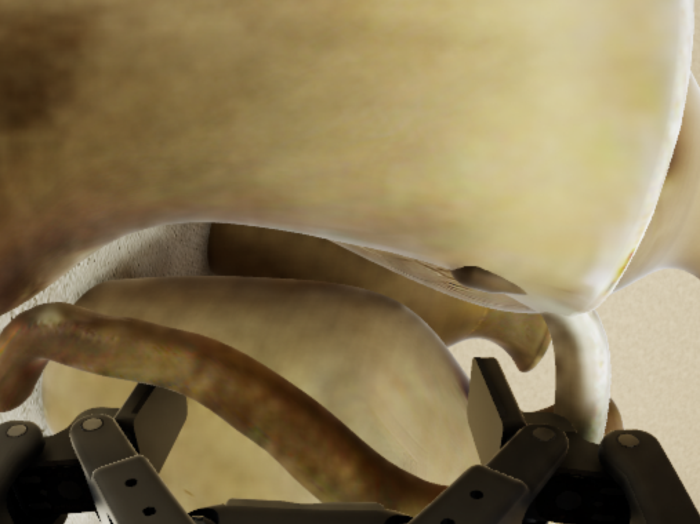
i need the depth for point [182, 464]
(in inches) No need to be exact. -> 12 in.
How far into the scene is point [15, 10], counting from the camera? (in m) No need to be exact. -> 0.08 m.
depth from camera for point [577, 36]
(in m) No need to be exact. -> 0.07 m.
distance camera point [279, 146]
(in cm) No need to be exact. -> 9 cm.
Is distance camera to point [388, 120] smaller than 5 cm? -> No.
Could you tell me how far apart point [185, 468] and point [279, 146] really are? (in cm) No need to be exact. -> 28 cm.
